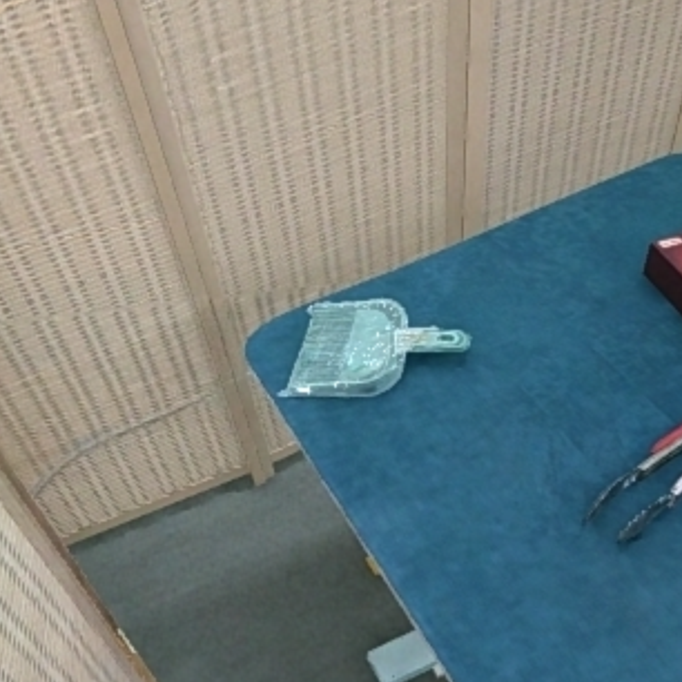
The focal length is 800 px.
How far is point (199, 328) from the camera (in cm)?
144.9
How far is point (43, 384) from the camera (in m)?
1.420
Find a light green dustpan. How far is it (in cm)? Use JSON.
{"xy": [346, 357], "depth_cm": 93.7}
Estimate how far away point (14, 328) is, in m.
1.319
